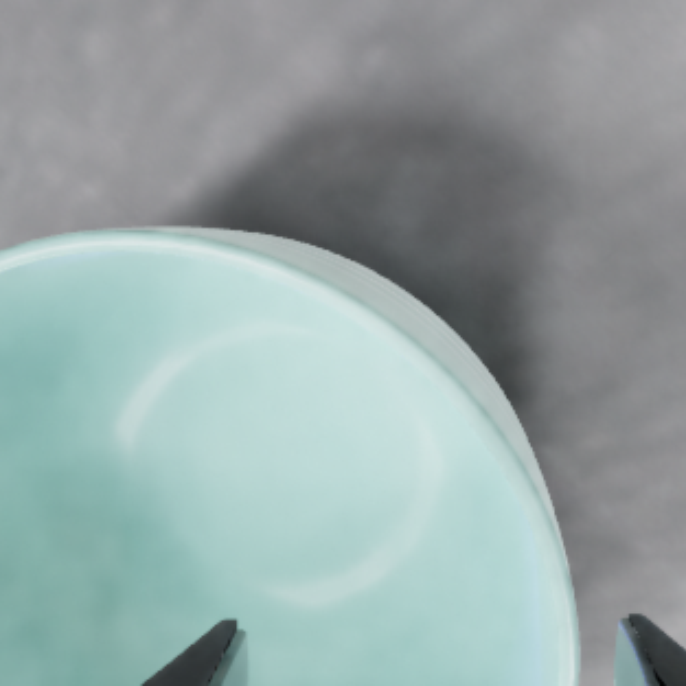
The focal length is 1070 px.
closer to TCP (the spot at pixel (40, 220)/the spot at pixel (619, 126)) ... the spot at pixel (619, 126)
